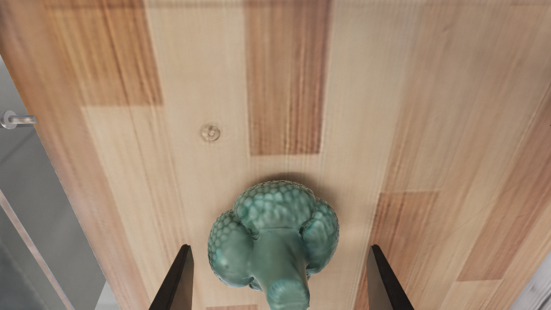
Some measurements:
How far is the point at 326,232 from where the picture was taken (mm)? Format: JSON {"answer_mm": 128}
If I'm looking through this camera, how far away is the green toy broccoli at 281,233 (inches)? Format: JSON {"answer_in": 4.8}
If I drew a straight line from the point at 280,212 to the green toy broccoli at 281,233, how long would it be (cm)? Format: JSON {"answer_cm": 0.8}
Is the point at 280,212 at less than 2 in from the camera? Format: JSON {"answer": false}
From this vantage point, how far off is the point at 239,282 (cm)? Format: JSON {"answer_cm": 12.6}
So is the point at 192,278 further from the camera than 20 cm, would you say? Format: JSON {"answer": false}
